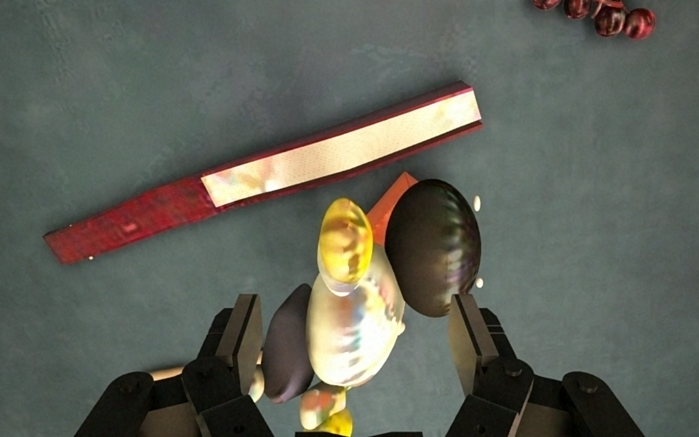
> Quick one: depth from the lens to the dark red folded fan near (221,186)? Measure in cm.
34.6
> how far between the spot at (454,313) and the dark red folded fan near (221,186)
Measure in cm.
22.0
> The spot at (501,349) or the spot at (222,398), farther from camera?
spot at (501,349)
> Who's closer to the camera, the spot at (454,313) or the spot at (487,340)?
spot at (487,340)
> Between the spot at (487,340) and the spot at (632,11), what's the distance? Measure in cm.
25.5
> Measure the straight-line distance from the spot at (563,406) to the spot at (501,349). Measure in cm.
2.6
